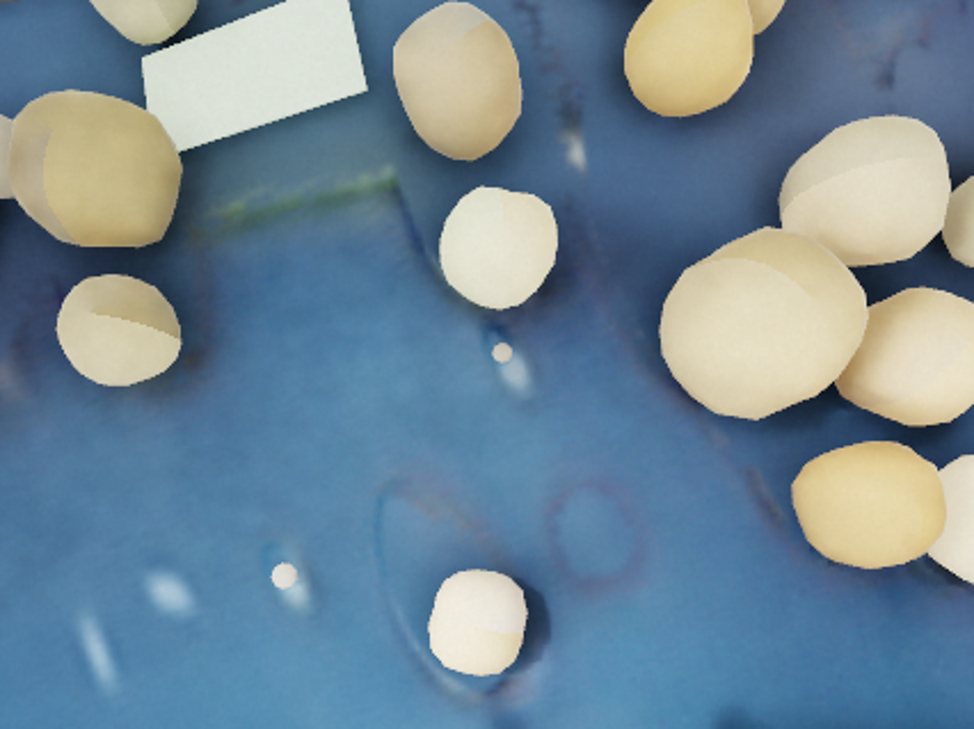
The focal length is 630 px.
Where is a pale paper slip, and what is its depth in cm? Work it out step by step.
Pixel: (261, 76)
Endpoints: (146, 102), (354, 35)
Size in the image = √((354 - 146)² + (102 - 35)²) = 219 px
Physical size ≈ 5.6 cm
Depth = focal length · physical size / size in the image = 630 · 5.6 / 219 = 16.1 cm
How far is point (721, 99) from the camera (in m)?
0.153
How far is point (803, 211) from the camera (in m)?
0.144
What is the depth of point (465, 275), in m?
0.137
